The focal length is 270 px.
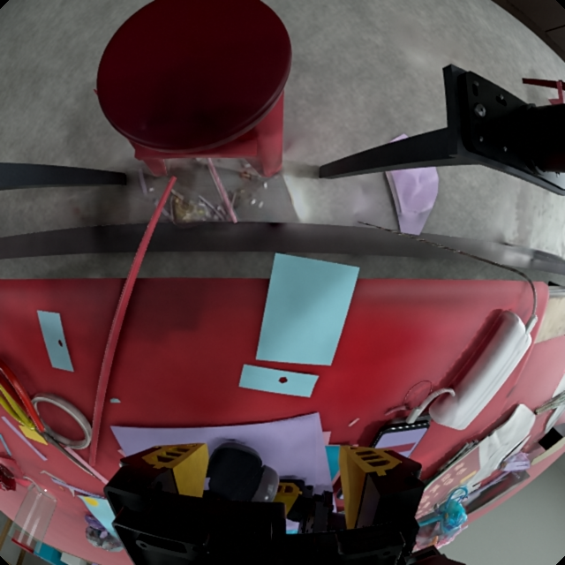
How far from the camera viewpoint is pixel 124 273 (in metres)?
0.873

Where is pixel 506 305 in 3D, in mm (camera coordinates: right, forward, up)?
(258, 237, -27)

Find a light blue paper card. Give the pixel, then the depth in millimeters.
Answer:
[289, 314], 199 millimeters

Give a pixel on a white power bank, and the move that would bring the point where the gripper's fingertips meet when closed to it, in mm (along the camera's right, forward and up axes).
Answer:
[485, 358], offset (222, 76, 30)

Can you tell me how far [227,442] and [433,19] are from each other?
5.206ft

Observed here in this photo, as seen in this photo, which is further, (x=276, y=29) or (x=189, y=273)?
(x=189, y=273)

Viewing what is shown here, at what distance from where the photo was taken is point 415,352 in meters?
0.233

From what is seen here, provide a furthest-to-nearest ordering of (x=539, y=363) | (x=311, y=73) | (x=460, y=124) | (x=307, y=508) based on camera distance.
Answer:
(x=311, y=73), (x=539, y=363), (x=307, y=508), (x=460, y=124)

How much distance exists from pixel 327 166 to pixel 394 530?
82.1 centimetres

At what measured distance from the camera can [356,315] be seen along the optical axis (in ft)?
0.688

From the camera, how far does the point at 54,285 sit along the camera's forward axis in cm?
17.0

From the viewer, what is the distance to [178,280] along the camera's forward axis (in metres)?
0.186

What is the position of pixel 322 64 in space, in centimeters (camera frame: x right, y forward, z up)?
(14.1, 72.9, 76.7)

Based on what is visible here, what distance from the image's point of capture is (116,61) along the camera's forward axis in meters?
0.286

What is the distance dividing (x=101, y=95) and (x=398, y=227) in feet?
3.257

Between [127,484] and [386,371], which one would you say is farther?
[386,371]

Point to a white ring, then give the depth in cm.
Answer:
(75, 415), 19.9 cm

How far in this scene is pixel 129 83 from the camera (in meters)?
0.307

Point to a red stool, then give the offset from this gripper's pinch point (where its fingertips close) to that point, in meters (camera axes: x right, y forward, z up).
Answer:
(182,72), offset (-0.153, 0.170, 0.444)

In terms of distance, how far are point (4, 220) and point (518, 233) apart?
2.495 metres

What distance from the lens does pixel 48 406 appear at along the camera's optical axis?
20.4cm
